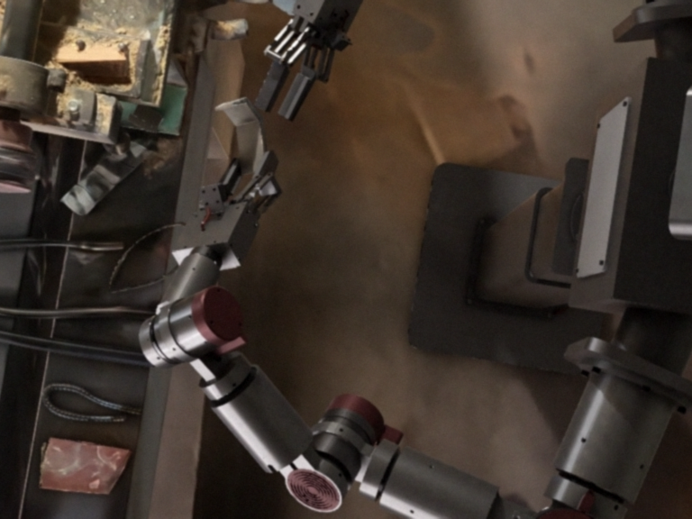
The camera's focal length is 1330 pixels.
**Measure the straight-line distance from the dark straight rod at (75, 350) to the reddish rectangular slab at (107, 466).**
0.18 meters

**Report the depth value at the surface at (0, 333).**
2.02 meters

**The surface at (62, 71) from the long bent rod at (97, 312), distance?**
0.45 meters

